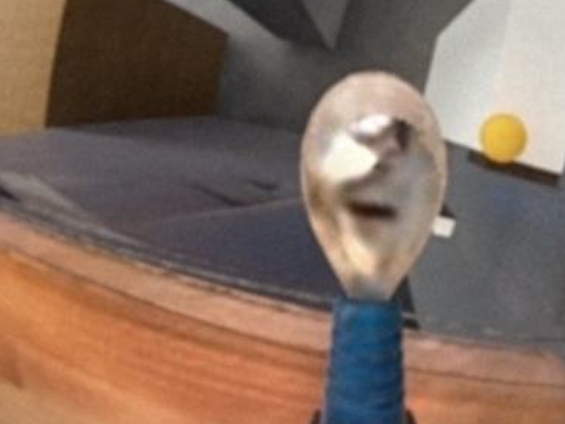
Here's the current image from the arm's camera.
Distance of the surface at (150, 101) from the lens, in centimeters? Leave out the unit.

59.0

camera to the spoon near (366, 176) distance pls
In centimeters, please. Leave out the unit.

9.5

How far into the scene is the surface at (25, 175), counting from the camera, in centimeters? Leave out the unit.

22.7

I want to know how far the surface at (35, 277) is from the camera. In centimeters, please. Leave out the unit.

13.1

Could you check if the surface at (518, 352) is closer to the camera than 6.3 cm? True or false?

false

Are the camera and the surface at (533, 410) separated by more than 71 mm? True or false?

true

